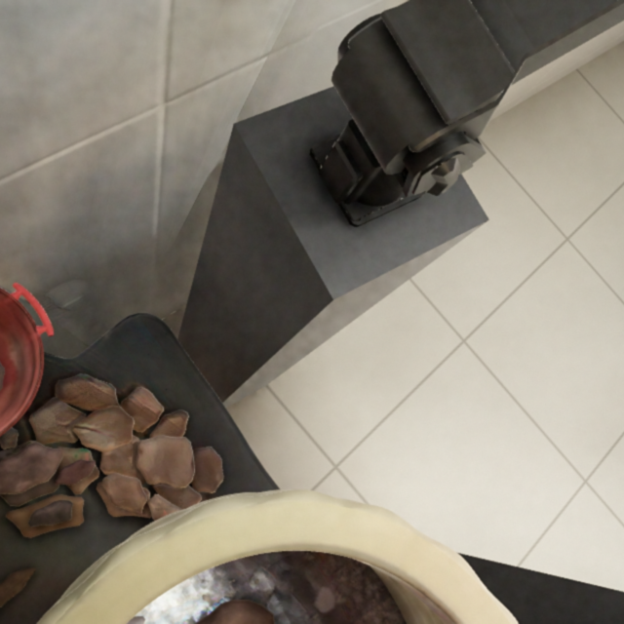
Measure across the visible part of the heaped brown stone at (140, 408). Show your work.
Real span ~ 3.3 cm
Edges: (129, 395), (153, 424)
Span in pixels = sqrt((153 - 129)**2 + (424 - 395)**2) = 38 px
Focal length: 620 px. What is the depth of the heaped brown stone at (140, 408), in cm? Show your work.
Distance = focal length * real span / span in pixels = 620 * 3.3 / 38 = 53.8 cm
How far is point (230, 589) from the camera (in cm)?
41.1
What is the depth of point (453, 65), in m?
0.307
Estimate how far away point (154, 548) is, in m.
0.259
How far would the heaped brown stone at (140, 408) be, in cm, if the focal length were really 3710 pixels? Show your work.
Distance = focal length * real span / span in pixels = 3710 * 3.3 / 38 = 322.2 cm
